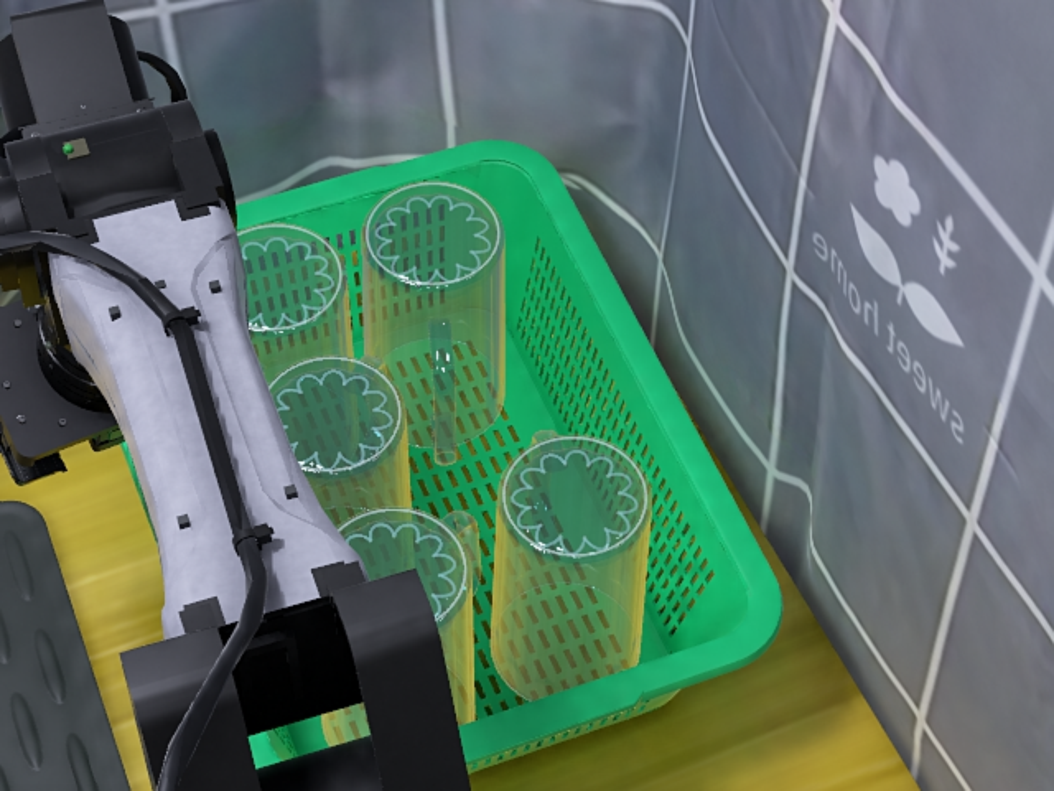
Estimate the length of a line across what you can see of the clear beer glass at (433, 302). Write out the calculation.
Physical size ≈ 14.4 cm
Edge pixels: (431, 181), (437, 462)
Size in the image = √((437 − 431)² + (462 − 181)²) = 281 px
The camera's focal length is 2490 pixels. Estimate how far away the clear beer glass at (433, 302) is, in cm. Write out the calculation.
Depth = focal length × physical size / size in the image = 2490 × 14.4 / 281 = 127.6 cm
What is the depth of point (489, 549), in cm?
129.3
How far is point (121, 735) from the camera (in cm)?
123.0
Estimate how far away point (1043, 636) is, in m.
1.025
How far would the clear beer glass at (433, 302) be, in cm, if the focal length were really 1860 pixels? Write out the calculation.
Depth = focal length × physical size / size in the image = 1860 × 14.4 / 281 = 95.3 cm
